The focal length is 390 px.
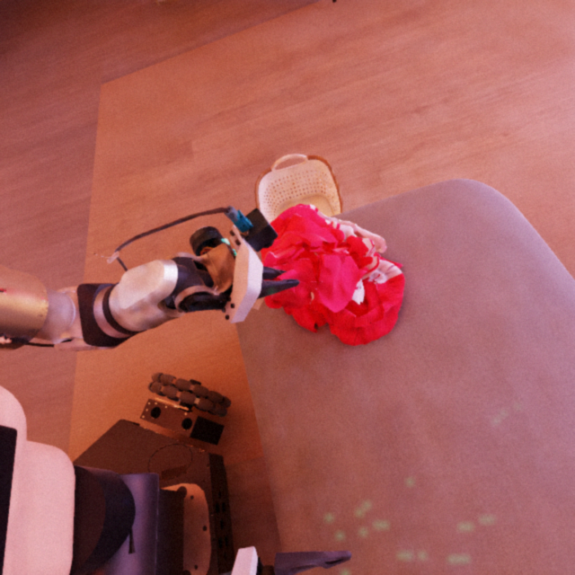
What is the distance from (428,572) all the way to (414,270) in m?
0.419

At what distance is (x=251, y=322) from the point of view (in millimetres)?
724

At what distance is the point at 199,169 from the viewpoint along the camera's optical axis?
1.469m

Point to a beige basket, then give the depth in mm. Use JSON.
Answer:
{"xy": [335, 204], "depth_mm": 1172}

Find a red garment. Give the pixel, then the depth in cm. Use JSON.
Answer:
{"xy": [321, 238], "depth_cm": 55.0}

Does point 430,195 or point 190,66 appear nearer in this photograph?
point 430,195

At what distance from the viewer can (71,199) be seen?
157.2 cm

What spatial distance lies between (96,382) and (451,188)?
1.077 m

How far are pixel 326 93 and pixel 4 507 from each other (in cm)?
154.3

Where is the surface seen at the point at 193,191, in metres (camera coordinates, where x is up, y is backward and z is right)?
(0.350, -1.421, -0.343)

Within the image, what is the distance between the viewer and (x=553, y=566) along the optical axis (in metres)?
0.438

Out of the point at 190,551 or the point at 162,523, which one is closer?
the point at 162,523

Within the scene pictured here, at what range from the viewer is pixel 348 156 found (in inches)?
51.80

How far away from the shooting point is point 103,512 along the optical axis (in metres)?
0.461

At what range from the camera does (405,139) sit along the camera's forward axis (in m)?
1.288

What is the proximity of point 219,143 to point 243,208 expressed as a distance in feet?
1.204

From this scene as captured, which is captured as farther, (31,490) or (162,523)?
(162,523)

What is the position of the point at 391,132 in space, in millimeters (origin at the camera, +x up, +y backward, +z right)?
(526, -1319, 352)

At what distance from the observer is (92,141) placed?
172.7 centimetres
